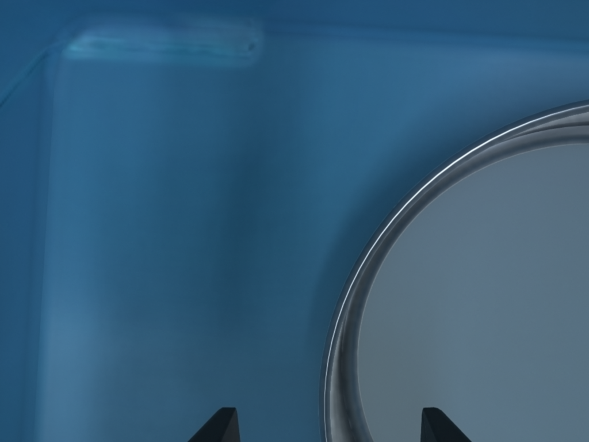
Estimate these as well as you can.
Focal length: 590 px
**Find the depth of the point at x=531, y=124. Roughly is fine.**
5 inches

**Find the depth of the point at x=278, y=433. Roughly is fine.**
7 inches

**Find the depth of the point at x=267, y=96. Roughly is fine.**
7 inches

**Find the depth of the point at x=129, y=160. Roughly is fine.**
7 inches

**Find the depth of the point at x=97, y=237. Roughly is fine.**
7 inches

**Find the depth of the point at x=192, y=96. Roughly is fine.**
7 inches

